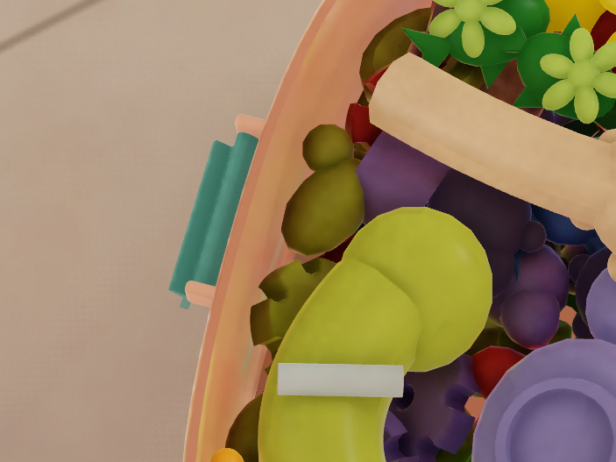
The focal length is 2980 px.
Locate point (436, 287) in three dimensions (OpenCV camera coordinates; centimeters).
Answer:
(4.7, 2.1, 108.9)

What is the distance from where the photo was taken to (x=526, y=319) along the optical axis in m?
1.122

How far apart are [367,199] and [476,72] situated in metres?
0.066

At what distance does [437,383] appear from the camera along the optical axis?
44.15 inches

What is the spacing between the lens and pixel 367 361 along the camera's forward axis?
1.080 metres

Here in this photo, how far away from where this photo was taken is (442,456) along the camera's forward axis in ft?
3.760

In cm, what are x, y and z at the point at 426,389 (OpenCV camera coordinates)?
(4.5, 6.0, 112.4)

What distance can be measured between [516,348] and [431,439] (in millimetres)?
58

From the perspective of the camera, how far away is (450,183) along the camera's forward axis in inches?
44.66

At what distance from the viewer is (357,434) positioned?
1073mm

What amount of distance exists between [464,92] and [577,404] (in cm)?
12.9

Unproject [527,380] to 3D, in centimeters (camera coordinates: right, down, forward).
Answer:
(8.0, 5.4, 107.8)

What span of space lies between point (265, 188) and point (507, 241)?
9.4 centimetres

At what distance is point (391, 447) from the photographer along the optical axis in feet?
3.665

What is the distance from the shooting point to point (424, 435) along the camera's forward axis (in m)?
1.117

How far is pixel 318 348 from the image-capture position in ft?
3.541

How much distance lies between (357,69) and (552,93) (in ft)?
0.346

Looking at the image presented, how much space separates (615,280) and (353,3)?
15.3cm
